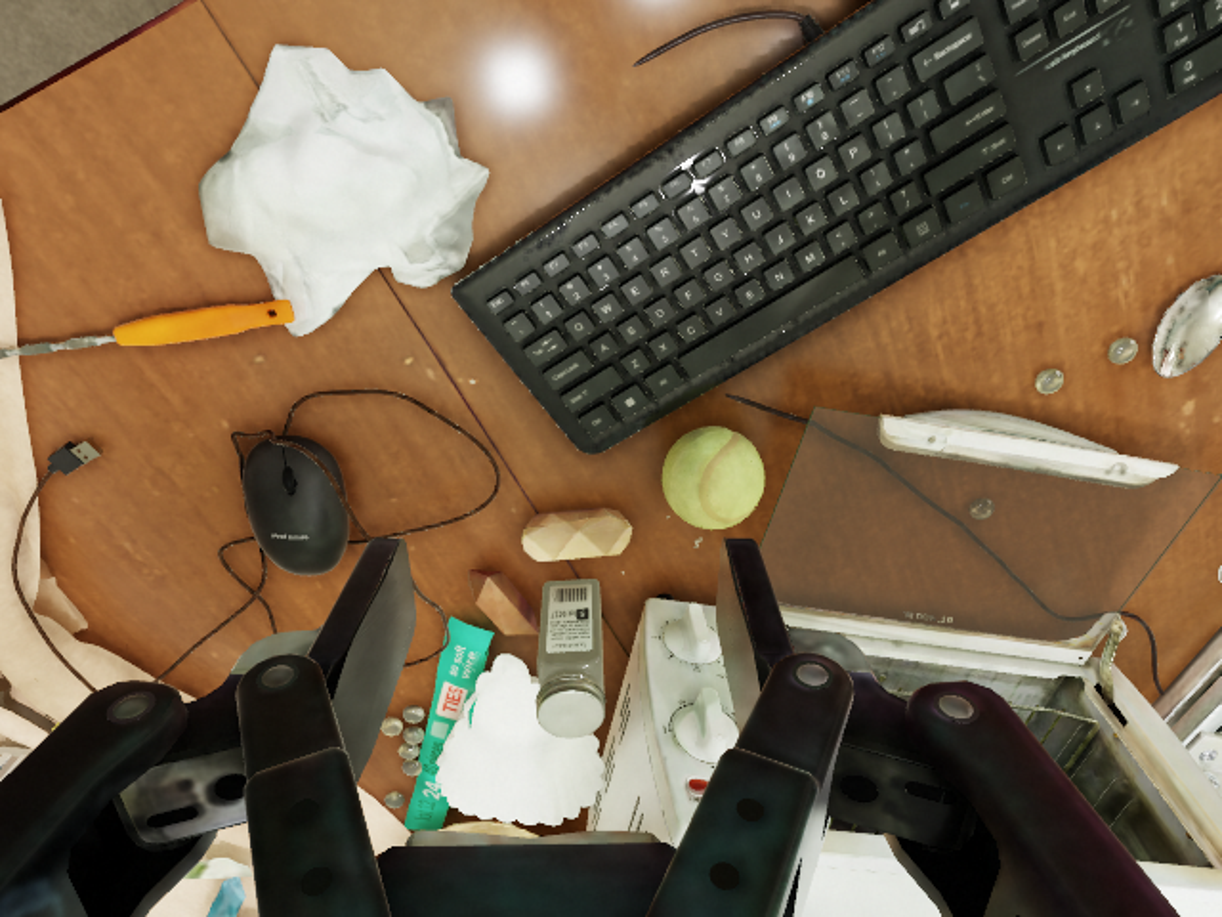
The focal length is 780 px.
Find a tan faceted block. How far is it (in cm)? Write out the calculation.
Pixel: (558, 543)
Edges: (521, 539), (631, 529)
Size in the image = sqrt((631 - 521)^2 + (539 - 529)^2) = 110 px
True size ≈ 7.3 cm
Depth = focal length * true size / size in the image = 780 * 7.3 / 110 = 51.8 cm
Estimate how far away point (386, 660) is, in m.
0.140
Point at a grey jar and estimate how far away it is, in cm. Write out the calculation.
Pixel: (568, 629)
Edges: (538, 634), (601, 634)
Size in the image = 601 - 538 = 63 px
True size ≈ 4.2 cm
Depth = focal length * true size / size in the image = 780 * 4.2 / 63 = 52.0 cm
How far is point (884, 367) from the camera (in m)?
0.491
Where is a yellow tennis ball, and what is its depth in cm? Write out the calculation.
Pixel: (720, 488)
Edges: (712, 426), (712, 529)
Size in the image = 529 - 426 = 103 px
True size ≈ 6.3 cm
Depth = focal length * true size / size in the image = 780 * 6.3 / 103 = 47.7 cm
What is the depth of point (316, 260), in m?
0.439
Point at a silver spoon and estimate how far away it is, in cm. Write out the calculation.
Pixel: (1182, 350)
Edges: (1186, 288), (1186, 372)
Size in the image = 372 - 288 = 84 px
True size ≈ 5.1 cm
Depth = focal length * true size / size in the image = 780 * 5.1 / 84 = 47.4 cm
